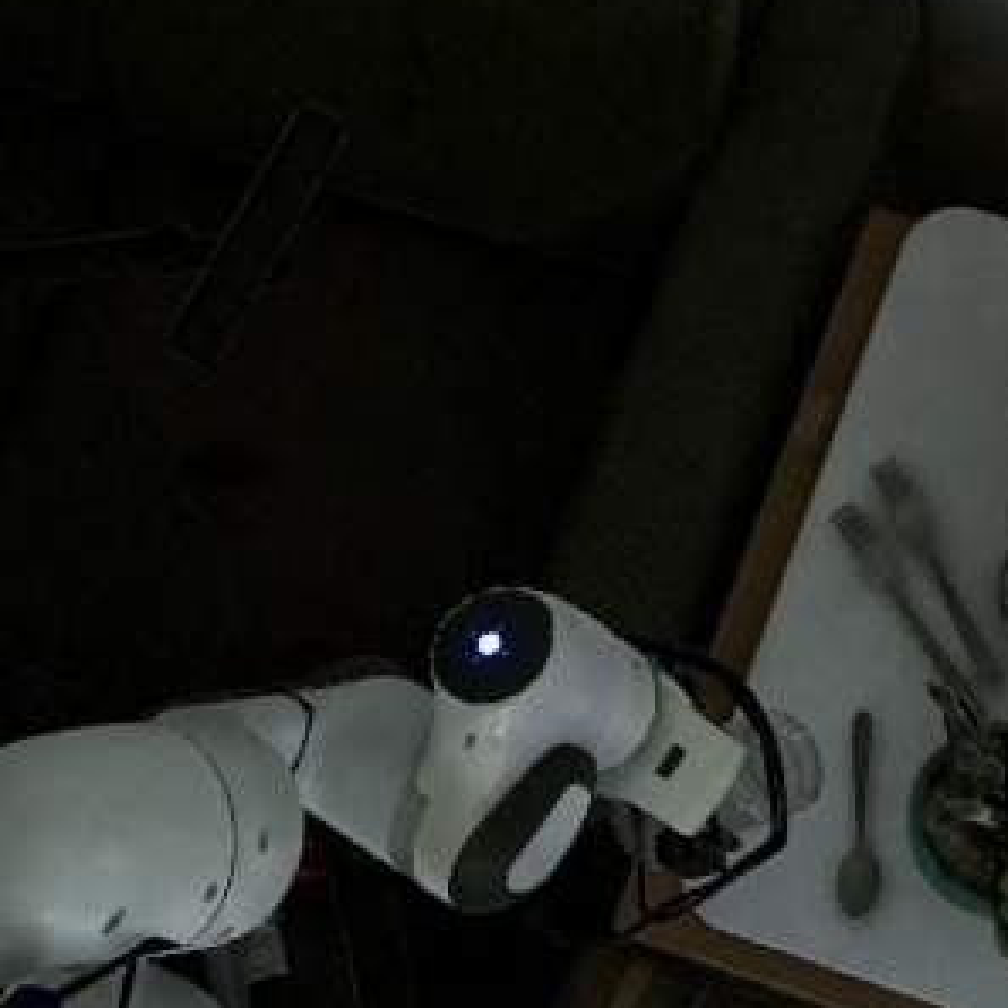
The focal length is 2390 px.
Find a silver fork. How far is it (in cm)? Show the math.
Pixel: (918, 527)
Edge pixels: (882, 463), (1001, 685)
Apparent size = √((1001 - 882)² + (685 - 463)²) = 252 px
Real size ≈ 19.6 cm
Depth = focal length × real size / apparent size = 2390 × 19.6 / 252 = 185.9 cm
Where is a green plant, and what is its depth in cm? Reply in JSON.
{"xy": [1002, 856], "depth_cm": 163.0}
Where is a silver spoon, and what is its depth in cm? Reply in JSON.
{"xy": [860, 880], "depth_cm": 177.8}
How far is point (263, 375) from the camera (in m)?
2.154
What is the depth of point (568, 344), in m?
2.146
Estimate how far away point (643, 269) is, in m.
2.109
